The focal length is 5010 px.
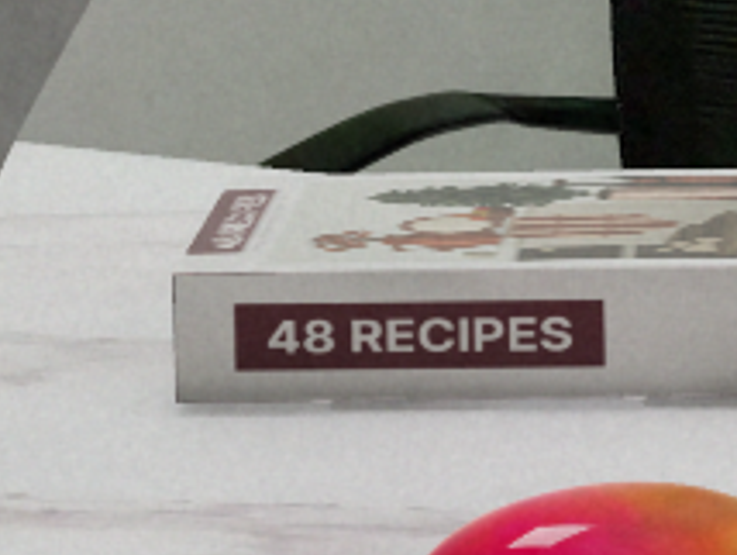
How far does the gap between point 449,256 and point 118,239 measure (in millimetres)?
284

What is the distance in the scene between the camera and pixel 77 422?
1.579 m

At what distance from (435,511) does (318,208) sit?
0.240 meters

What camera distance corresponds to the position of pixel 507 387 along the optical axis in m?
1.585

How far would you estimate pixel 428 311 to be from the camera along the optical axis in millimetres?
1581

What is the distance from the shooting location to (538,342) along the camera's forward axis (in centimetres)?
158.0

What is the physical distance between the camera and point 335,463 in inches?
59.71

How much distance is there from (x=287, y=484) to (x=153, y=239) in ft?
1.207

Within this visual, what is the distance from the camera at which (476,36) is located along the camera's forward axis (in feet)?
9.270

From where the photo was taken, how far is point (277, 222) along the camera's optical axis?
65.21 inches

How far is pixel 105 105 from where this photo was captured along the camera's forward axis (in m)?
3.000

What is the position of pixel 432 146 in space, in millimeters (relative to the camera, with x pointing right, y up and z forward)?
(36, 75, 2859)

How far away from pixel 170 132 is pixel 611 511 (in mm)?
1736

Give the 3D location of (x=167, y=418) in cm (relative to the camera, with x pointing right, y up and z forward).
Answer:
(-6.3, -4.5, 158.0)
